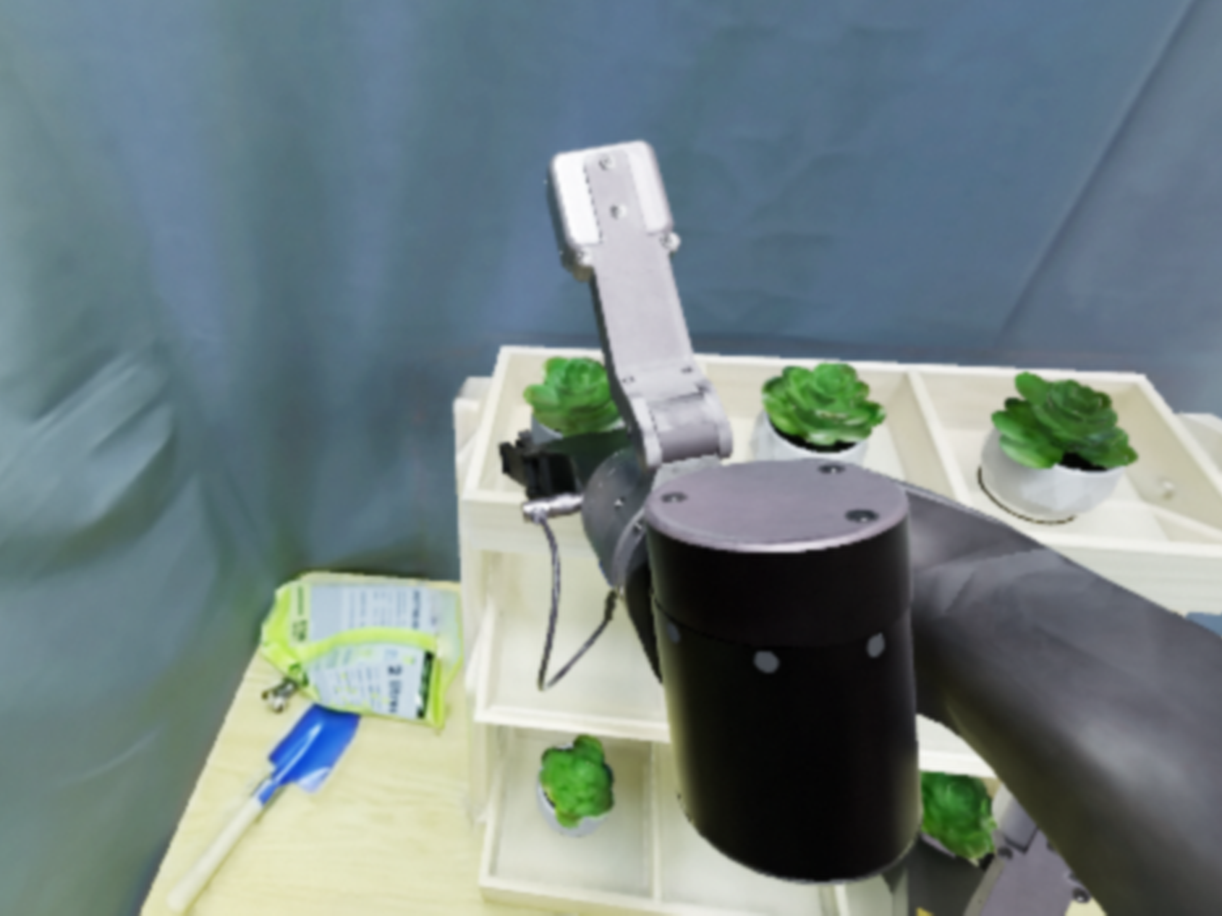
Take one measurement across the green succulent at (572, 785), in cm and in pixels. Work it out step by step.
True span ≈ 6.0 cm
Edges: (536, 785), (612, 785)
Span in the image = 612 - 536 = 76 px
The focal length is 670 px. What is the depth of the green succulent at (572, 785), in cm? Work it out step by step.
Depth = focal length · true span / span in the image = 670 · 6.0 / 76 = 52.9 cm
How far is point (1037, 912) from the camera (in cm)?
32.0
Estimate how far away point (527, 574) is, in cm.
51.0
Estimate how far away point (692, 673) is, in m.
0.146
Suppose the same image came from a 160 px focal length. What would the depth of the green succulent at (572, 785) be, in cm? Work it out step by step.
Depth = focal length · true span / span in the image = 160 · 6.0 / 76 = 12.6 cm
